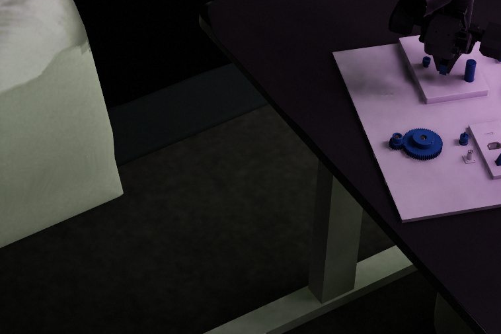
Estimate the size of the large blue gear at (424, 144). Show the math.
Physical size: about 5.9 cm
Opposite edges: (403, 141), (442, 147)
Size in the image = sqrt((442 - 403)^2 + (147 - 141)^2) = 39 px
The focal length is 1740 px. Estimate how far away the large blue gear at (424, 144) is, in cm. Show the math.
Distance from the camera = focal length * physical size / size in the image = 1740 * 5.9 / 39 = 263.2 cm
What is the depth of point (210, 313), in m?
3.528
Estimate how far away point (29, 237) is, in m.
3.643
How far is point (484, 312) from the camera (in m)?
2.461
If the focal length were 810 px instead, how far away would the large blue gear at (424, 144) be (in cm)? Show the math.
Distance from the camera = focal length * physical size / size in the image = 810 * 5.9 / 39 = 122.5 cm
